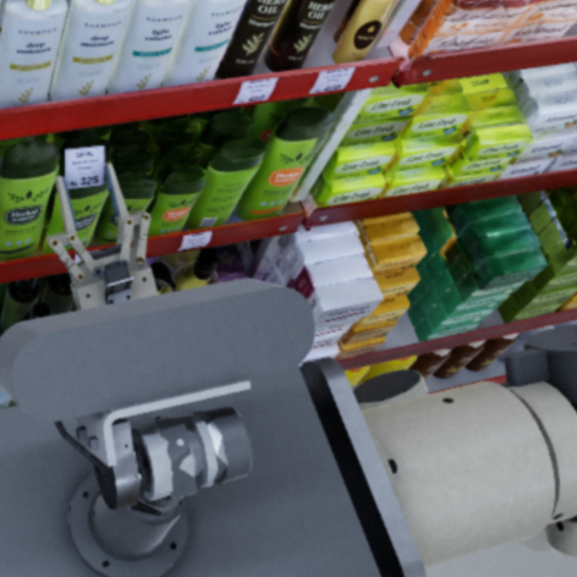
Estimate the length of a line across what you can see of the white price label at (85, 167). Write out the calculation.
Actual span: about 4.0 cm
Endpoints: (65, 167), (103, 167)
Span in pixels = 103 - 65 = 38 px
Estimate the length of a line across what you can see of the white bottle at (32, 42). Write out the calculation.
Actual span: about 5.4 cm
Endpoints: (0, 35), (57, 48)
Span in pixels = sqrt((57 - 0)^2 + (48 - 35)^2) = 58 px
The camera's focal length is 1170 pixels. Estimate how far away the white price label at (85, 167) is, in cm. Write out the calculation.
Distance = focal length * actual span / span in pixels = 1170 * 4.0 / 38 = 123.2 cm
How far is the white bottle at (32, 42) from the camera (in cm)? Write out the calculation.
Distance = focal length * actual span / span in pixels = 1170 * 5.4 / 58 = 108.9 cm
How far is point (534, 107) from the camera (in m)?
1.507
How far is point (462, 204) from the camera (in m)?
1.688
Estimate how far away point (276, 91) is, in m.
1.238
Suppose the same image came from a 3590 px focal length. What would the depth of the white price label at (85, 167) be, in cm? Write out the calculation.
Distance = focal length * actual span / span in pixels = 3590 * 4.0 / 38 = 377.9 cm
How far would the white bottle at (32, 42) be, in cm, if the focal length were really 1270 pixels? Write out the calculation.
Distance = focal length * actual span / span in pixels = 1270 * 5.4 / 58 = 118.2 cm
